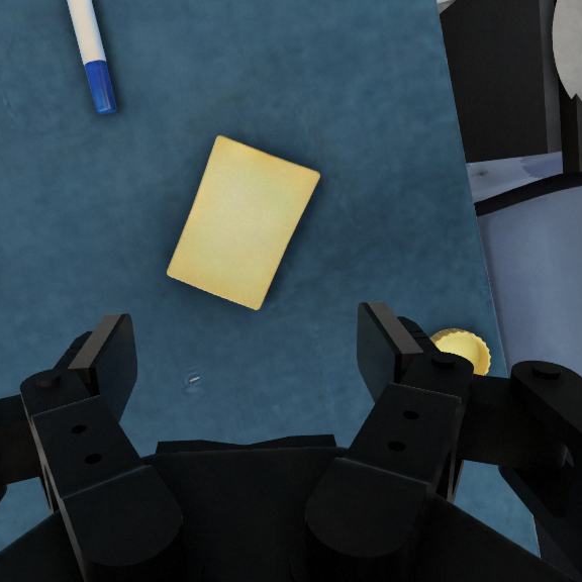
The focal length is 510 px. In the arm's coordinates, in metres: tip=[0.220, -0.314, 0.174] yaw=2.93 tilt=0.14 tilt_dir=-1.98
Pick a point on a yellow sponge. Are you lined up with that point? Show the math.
Yellow sponge: at (275, 197)
Spot straight below the gripper: (237, 258)
Error right in the picture ≈ 0.027 m
Error up in the picture ≈ 0.038 m
Picture right, in the arm's axes = (cos(yaw), sin(yaw)) = (cos(2.93), sin(2.93)) = (-0.978, 0.210)
Picture up, in the arm's axes = (-sin(yaw), cos(yaw)) = (-0.210, -0.978)
Move = error right × picture right + error up × picture up = 0.027 × (-0.978, 0.210) + 0.038 × (-0.210, -0.978) = (-0.034, -0.031) m
Target = tip + move = (0.220, -0.314) + (-0.034, -0.031) = (0.186, -0.345) m
Length of the move = √((-0.034)² + (-0.031)²) = 0.046 m
Lined up (within 0.02 m)? 0.046 ≥ 0.02, so no
